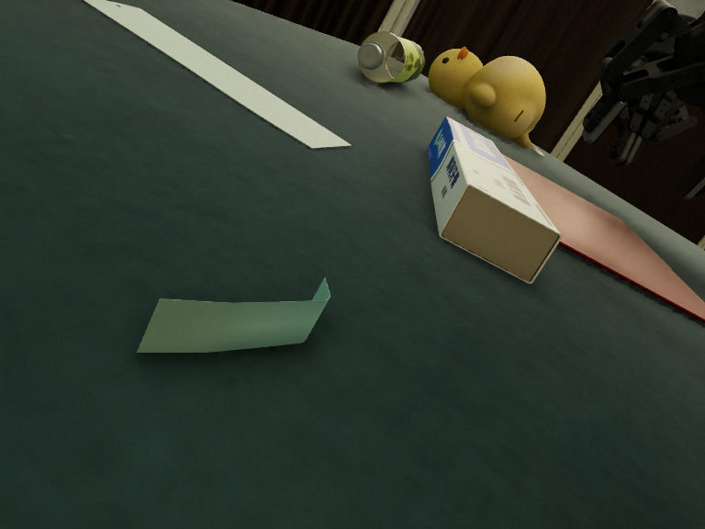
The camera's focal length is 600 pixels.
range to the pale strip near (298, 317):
18.2 centimetres.
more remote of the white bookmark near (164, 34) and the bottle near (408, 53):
The bottle.
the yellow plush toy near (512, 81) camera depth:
89.4 centimetres.
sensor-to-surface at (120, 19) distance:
41.7 centimetres.
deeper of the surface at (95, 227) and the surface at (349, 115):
The surface at (349, 115).
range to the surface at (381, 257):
28.7 centimetres.
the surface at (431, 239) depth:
34.8 centimetres.
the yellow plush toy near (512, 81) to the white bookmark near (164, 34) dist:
59.7 centimetres.
